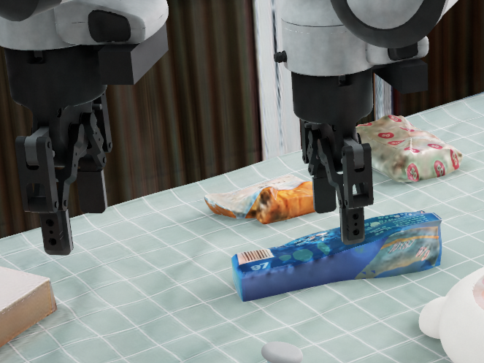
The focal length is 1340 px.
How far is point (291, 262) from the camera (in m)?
1.340
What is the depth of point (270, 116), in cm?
182.8
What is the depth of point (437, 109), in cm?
181.9
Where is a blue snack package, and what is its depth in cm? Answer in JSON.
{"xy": [292, 263], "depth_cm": 134.0}
